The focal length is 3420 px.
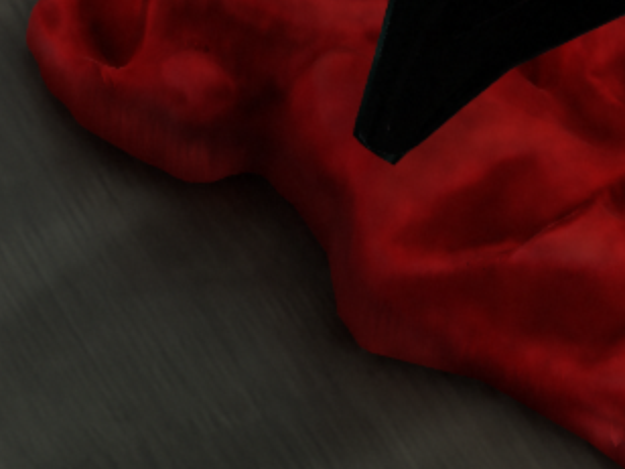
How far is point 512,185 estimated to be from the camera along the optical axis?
71.7 cm

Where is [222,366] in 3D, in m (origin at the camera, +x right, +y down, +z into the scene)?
(-0.019, 0.028, 0.730)

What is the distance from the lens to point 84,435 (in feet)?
2.356

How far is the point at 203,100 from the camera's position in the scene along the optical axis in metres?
0.739

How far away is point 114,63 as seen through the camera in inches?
30.12

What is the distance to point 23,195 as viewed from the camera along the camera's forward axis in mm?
753

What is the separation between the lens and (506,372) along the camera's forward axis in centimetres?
72.2

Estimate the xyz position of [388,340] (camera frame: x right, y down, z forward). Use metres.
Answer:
(0.016, 0.022, 0.726)

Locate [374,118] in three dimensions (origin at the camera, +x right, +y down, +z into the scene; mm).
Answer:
(12, -22, 649)

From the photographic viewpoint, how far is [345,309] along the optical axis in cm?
73.1

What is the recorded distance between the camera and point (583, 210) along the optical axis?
0.712 metres

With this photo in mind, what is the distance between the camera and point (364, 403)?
2.382 ft
